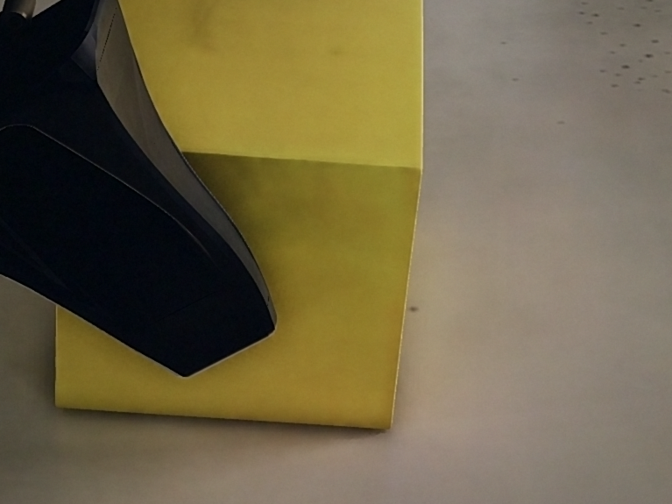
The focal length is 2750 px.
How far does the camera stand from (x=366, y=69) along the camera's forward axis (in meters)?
0.474

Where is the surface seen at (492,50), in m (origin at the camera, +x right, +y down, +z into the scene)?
(0.033, -0.043, 0.584)

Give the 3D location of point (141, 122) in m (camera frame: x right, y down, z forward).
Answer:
(-0.030, -0.020, 0.417)

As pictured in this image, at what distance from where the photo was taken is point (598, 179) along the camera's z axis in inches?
21.74

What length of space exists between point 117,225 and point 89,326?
0.150 ft

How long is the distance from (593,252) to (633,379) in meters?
0.036

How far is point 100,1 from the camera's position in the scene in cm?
40.4

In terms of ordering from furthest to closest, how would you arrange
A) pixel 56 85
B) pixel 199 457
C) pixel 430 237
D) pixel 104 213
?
1. pixel 430 237
2. pixel 199 457
3. pixel 104 213
4. pixel 56 85

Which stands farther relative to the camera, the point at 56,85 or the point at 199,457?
the point at 199,457

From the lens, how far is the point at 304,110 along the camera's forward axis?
463 mm

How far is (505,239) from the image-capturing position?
21.08 inches

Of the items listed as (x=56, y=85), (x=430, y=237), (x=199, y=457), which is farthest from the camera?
(x=430, y=237)

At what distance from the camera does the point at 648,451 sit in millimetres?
492

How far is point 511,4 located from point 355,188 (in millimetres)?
152

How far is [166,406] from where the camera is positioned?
0.488 meters

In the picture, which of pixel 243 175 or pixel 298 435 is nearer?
pixel 243 175

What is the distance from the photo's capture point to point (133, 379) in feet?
1.590

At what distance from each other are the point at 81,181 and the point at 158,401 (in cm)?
7.0

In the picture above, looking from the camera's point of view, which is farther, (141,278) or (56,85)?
(141,278)

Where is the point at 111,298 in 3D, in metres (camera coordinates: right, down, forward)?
(-0.036, 0.008, 0.444)

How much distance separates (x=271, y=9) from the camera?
1.593 ft

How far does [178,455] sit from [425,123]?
0.111m
